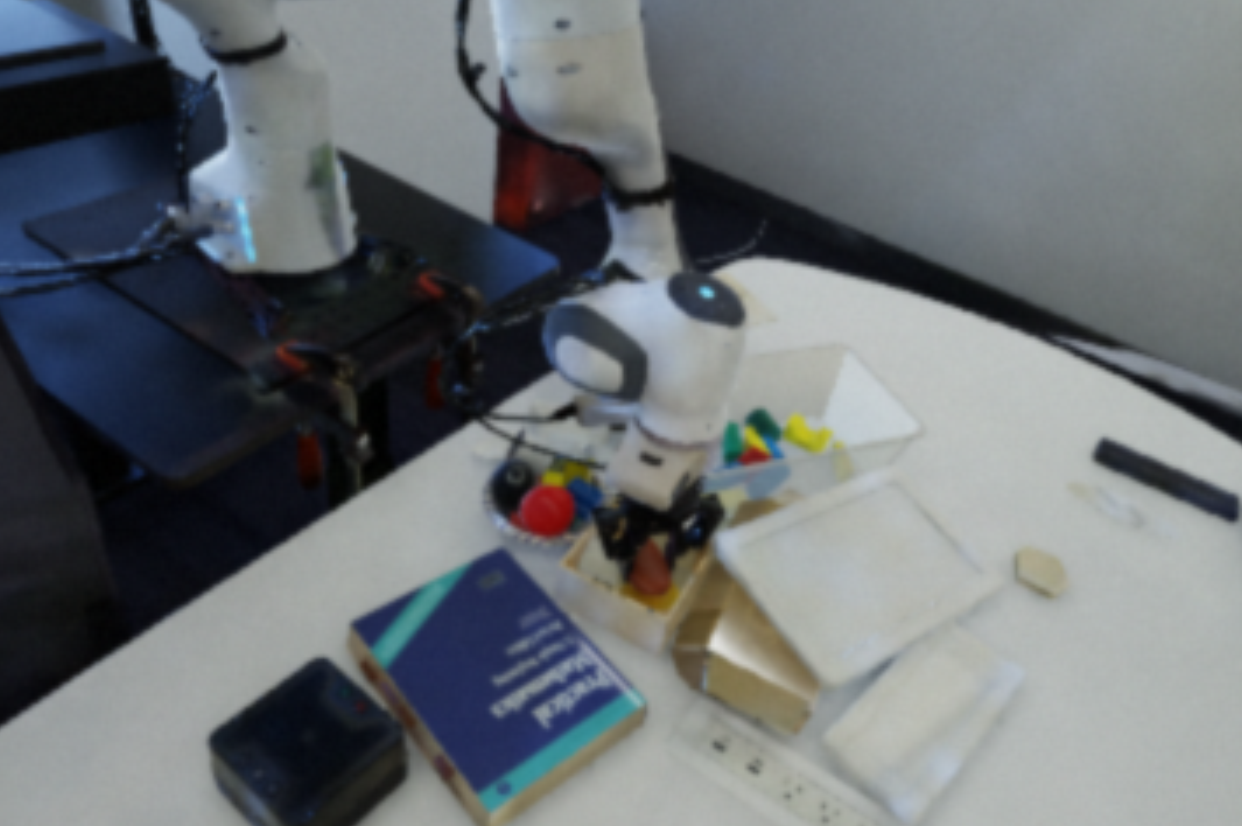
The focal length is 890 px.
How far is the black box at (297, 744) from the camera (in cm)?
76.0
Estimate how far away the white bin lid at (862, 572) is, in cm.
104.0
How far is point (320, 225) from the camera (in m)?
1.021
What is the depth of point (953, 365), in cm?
148.0
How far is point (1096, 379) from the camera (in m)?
1.515
